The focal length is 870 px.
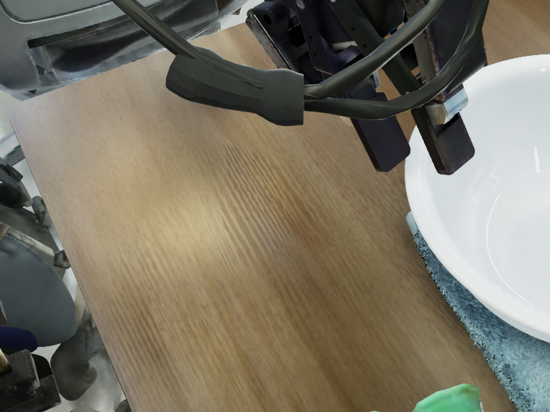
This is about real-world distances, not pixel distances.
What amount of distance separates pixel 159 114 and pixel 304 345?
0.24m

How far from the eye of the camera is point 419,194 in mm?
464

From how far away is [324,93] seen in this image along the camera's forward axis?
27.1cm

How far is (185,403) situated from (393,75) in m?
0.23

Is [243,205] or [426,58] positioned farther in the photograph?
[243,205]

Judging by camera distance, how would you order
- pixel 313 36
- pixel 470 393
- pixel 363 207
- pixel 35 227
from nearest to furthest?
pixel 470 393 → pixel 313 36 → pixel 363 207 → pixel 35 227

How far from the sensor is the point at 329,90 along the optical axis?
0.27m

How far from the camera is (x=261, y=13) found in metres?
0.44

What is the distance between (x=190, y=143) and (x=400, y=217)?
170mm

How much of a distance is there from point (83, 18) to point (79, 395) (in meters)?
0.53

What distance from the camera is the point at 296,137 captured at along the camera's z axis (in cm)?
64.1

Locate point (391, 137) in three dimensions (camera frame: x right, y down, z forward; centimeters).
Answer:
(6.1, -3.6, 45.0)

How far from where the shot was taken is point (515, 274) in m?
0.51

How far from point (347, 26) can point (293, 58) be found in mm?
67

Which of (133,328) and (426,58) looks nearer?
(426,58)

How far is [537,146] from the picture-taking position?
554 mm

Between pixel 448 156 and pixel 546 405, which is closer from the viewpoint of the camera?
pixel 448 156

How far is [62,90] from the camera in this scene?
698 mm

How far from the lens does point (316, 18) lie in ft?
1.34

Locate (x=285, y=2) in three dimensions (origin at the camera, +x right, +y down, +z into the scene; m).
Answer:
(0.005, -0.101, 0.429)

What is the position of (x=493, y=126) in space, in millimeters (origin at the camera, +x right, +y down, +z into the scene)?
(138, -50, 541)

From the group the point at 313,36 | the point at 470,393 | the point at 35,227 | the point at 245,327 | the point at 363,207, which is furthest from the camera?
the point at 35,227

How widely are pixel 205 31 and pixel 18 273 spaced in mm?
476
